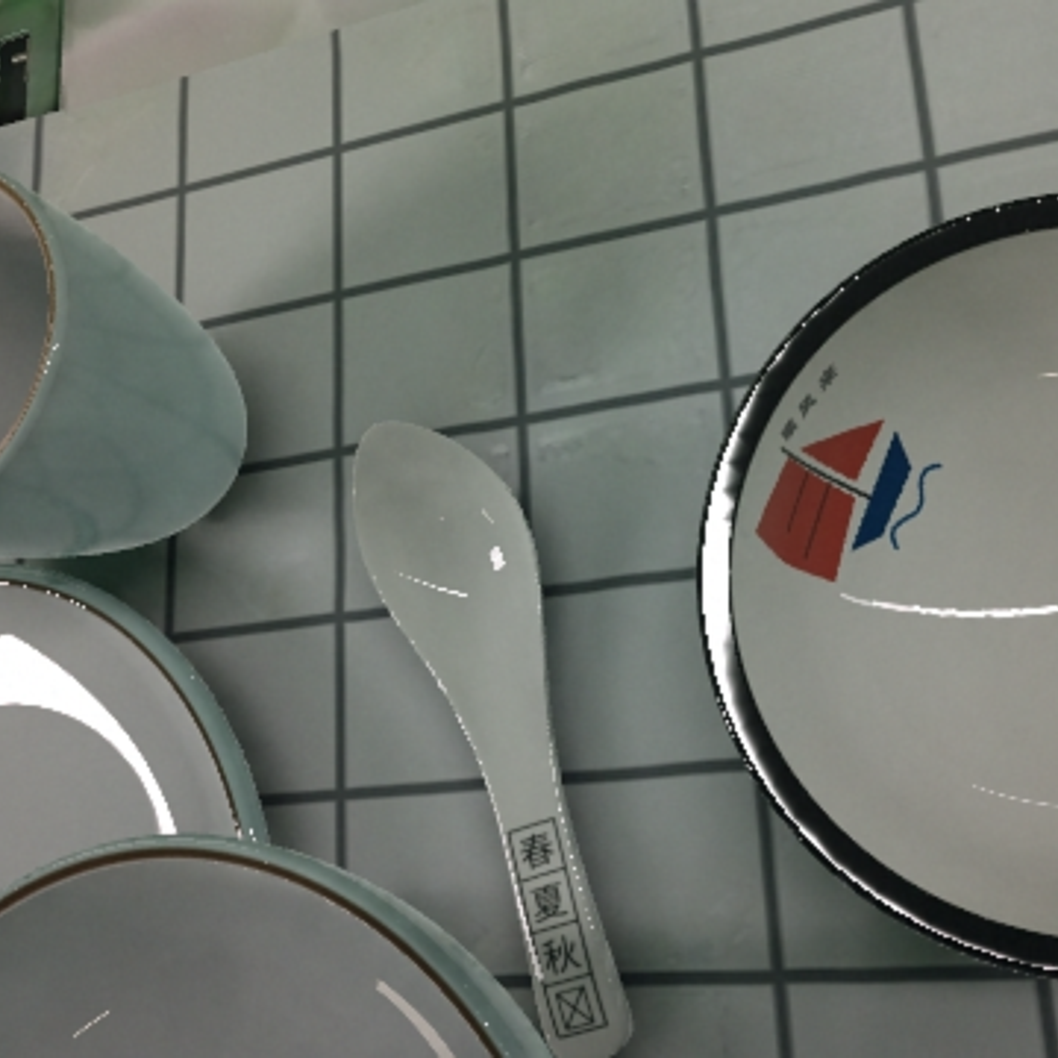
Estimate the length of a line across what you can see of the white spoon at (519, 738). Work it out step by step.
True size: about 12.7 cm
Edge pixels: (399, 420), (631, 1031)
Size in pixels = sqrt((631 - 399)^2 + (1031 - 420)^2) = 654 px
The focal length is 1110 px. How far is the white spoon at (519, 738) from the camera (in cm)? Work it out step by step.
Distance = focal length * true size / size in pixels = 1110 * 12.7 / 654 = 21.6 cm
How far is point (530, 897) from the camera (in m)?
0.217
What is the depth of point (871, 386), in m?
0.191
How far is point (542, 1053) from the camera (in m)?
0.133
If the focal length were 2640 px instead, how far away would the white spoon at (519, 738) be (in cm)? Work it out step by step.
Distance = focal length * true size / size in pixels = 2640 * 12.7 / 654 = 51.3 cm
